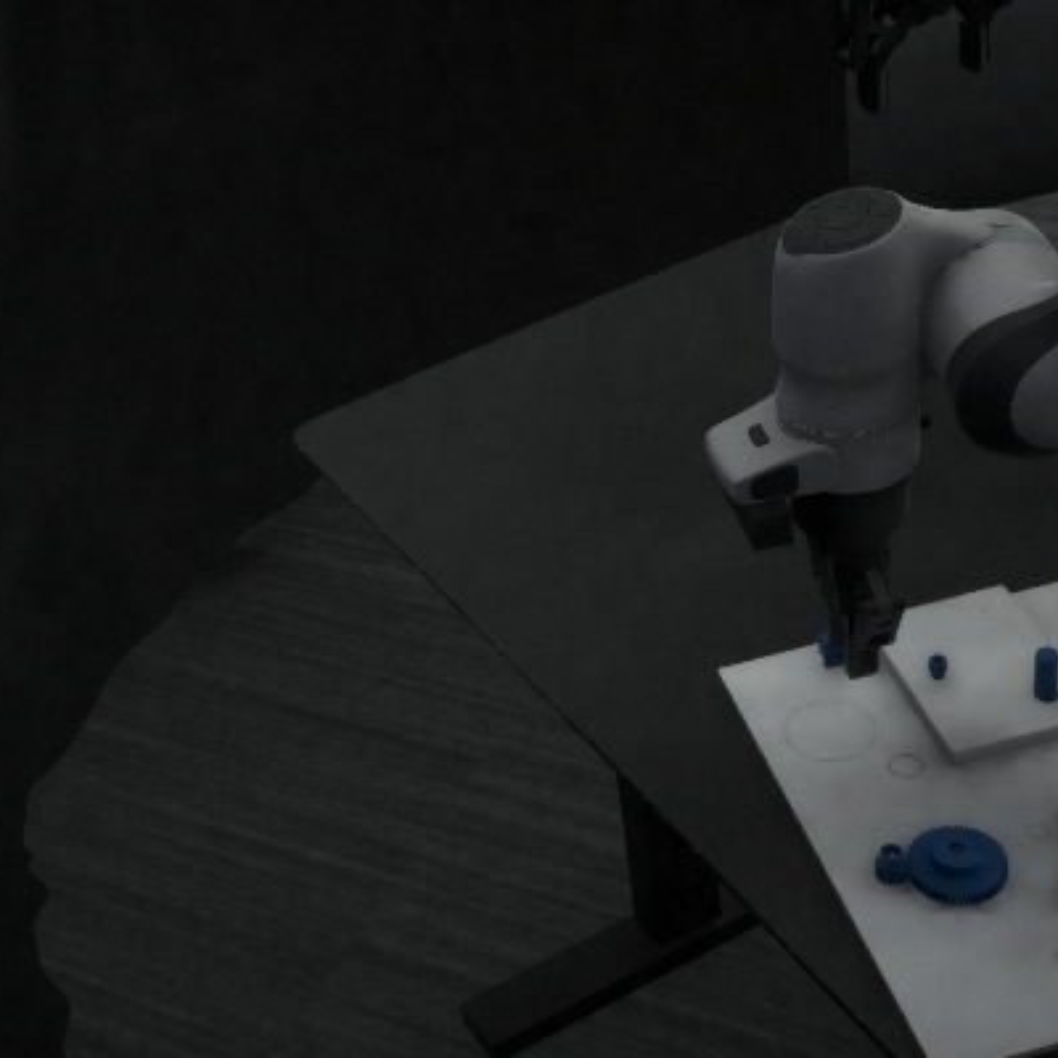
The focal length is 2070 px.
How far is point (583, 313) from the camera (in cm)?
196.5
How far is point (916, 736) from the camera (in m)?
1.432
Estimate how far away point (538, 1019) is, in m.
2.207
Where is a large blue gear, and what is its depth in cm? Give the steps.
Pixel: (966, 874)
Opposite edges: (910, 866), (1007, 866)
Size in pixels = 1007 - 910 = 97 px
Physical size ~ 5.9 cm
Depth = focal length * physical size / size in pixels = 2070 * 5.9 / 97 = 125.9 cm
